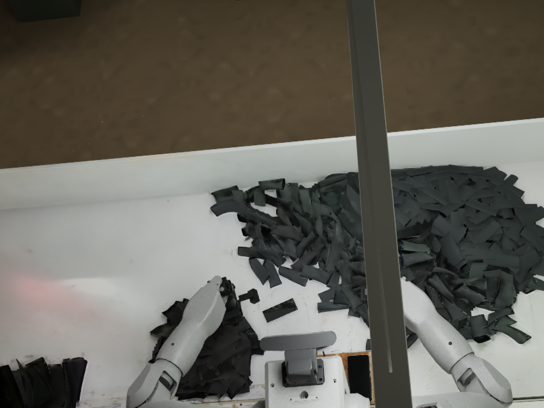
depth from camera for the flat black strip at pixel (286,306)
Answer:
3.03 m
Find the depth of the grey sleeve at pixel (258,273).
Answer:
3.11 m
Please compare the surface at (323,282) and the surface at (477,404) and say which is nearer to the camera.
Answer:
the surface at (477,404)
What depth would a depth sensor at the camera report for the surface at (337,192)?
Answer:
3.15 m
